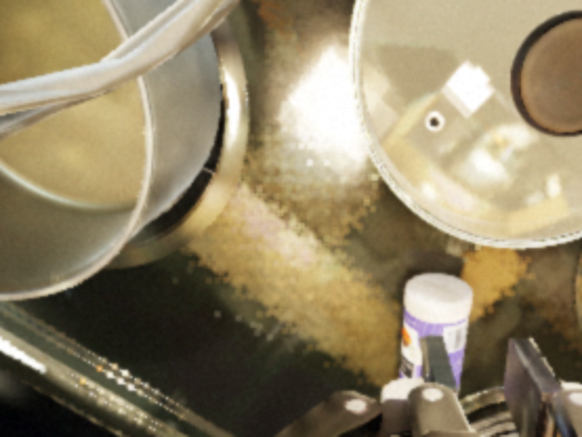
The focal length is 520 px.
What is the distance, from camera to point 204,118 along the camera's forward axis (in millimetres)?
293

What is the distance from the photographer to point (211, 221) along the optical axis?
366 mm

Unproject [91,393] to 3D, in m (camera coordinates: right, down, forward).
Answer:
(-0.152, 0.145, 0.426)

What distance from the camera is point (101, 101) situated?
13.26 inches

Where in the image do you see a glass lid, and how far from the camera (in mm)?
(494, 47), 254 mm

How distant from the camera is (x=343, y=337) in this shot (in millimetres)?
381

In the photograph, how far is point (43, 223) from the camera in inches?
13.23

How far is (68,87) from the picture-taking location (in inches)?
4.03

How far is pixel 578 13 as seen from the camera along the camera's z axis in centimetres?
21.6

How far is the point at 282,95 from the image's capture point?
332 mm
